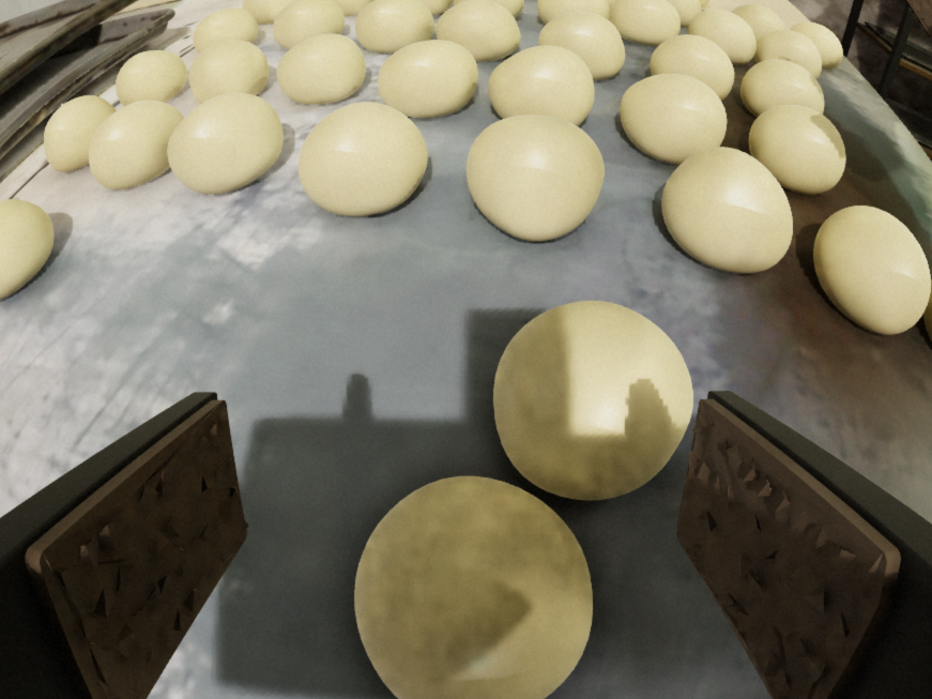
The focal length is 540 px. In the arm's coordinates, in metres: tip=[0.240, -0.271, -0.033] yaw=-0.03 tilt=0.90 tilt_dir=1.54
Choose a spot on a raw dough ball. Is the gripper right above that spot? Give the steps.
Raw dough ball: at (463, 601)
Spot straight below the gripper: (462, 541)
Gap right in the picture ~ 0.000 m
Gap up in the picture ~ -0.013 m
Picture right, in the arm's axes = (cos(yaw), sin(yaw)) = (cos(-0.03), sin(-0.03)) = (1.000, -0.030)
Picture up, in the arm's axes = (-sin(yaw), cos(yaw)) = (0.030, 1.000)
Move = gap right * picture right + gap up * picture up = 0.000 * (1.000, -0.030) + (-0.013) * (0.030, 1.000) = (0.000, -0.013) m
Target = tip + move = (0.240, -0.271) + (0.000, -0.013) = (0.240, -0.284) m
Length of the move = sqrt(0.000**2 + (-0.013)**2) = 0.013 m
Lined up (within 0.02 m)? 0.013 < 0.02, so yes
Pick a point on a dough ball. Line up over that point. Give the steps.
Dough ball: at (795, 148)
Spot straight below the gripper: (462, 541)
Gap right in the picture ~ 0.172 m
Gap up in the picture ~ 0.187 m
Picture right, in the arm's axes = (cos(yaw), sin(yaw)) = (cos(-0.03), sin(-0.03)) = (1.000, -0.030)
Picture up, in the arm's axes = (-sin(yaw), cos(yaw)) = (0.030, 1.000)
Move = gap right * picture right + gap up * picture up = 0.172 * (1.000, -0.030) + 0.187 * (0.030, 1.000) = (0.178, 0.182) m
Target = tip + move = (0.240, -0.271) + (0.178, 0.182) = (0.418, -0.089) m
Length of the move = sqrt(0.178**2 + 0.182**2) = 0.255 m
Lined up before the move (within 0.02 m)? 0.255 >= 0.02, so no
